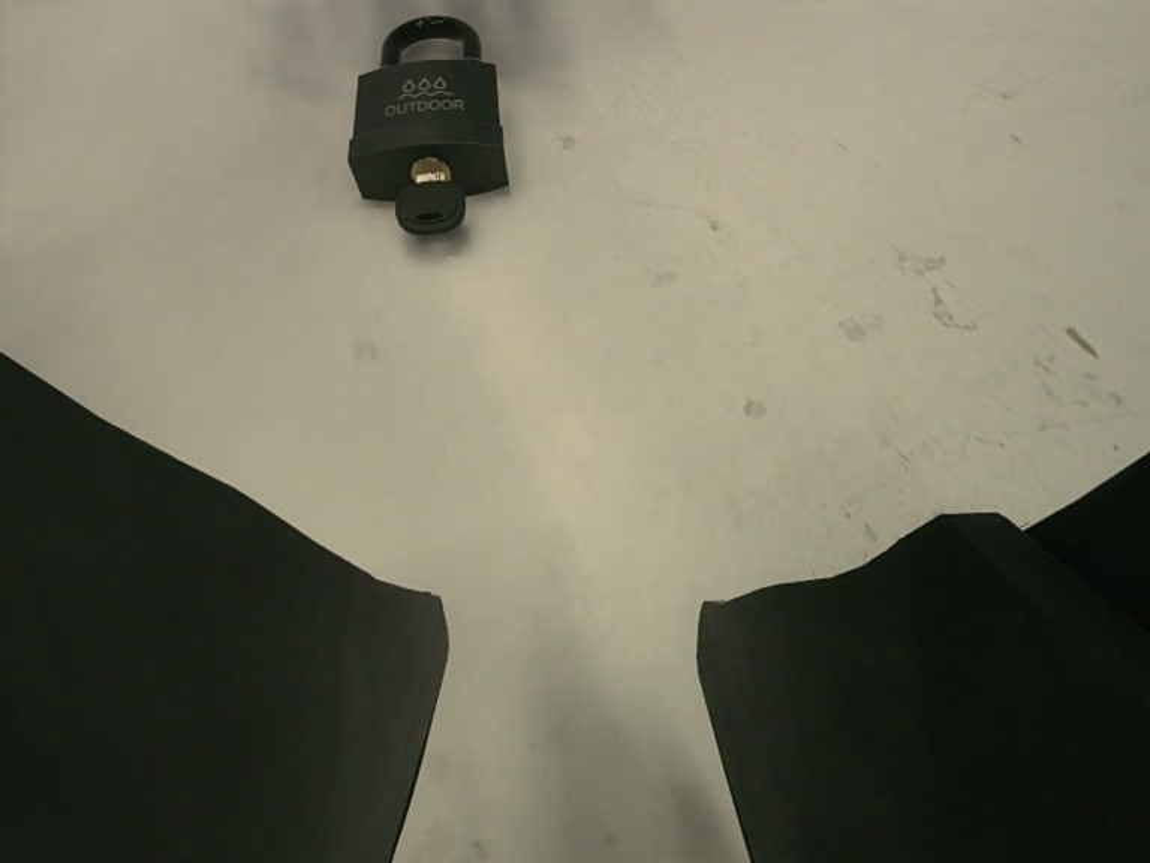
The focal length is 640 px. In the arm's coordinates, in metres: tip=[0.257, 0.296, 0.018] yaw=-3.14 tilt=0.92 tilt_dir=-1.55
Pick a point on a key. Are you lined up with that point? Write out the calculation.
Key: pixel (434, 197)
Spot straight below the gripper: (578, 650)
Offset right in the picture ≈ -0.051 m
Offset up in the picture ≈ 0.151 m
Picture right, in the arm's axes = (cos(yaw), sin(yaw)) = (cos(-3.14), sin(-3.14)) = (-1.000, -0.002)
Picture up, in the arm's axes = (-sin(yaw), cos(yaw)) = (0.002, -1.000)
Move = offset right × picture right + offset up × picture up = -0.051 × (-1.000, -0.002) + 0.151 × (0.002, -1.000) = (0.051, -0.151) m
Goal = tip + move = (0.257, 0.296) + (0.051, -0.151) = (0.308, 0.145) m
Distance to move = √(0.051² + (-0.151)²) = 0.159 m
Lined up (within 0.02 m)? 0.159 ≥ 0.02, so no
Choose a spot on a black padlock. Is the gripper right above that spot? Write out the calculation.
Black padlock: pixel (442, 132)
Spot straight below the gripper: (578, 650)
Offset right in the picture ≈ -0.048 m
Offset up in the picture ≈ 0.172 m
Picture right, in the arm's axes = (cos(yaw), sin(yaw)) = (cos(-3.14), sin(-3.14)) = (-1.000, -0.002)
Picture up, in the arm's axes = (-sin(yaw), cos(yaw)) = (0.002, -1.000)
Move = offset right × picture right + offset up × picture up = -0.048 × (-1.000, -0.002) + 0.172 × (0.002, -1.000) = (0.048, -0.172) m
Goal = tip + move = (0.257, 0.296) + (0.048, -0.172) = (0.305, 0.124) m
Distance to move = √(0.048² + (-0.172)²) = 0.179 m
Lined up (within 0.02 m)? 0.179 ≥ 0.02, so no
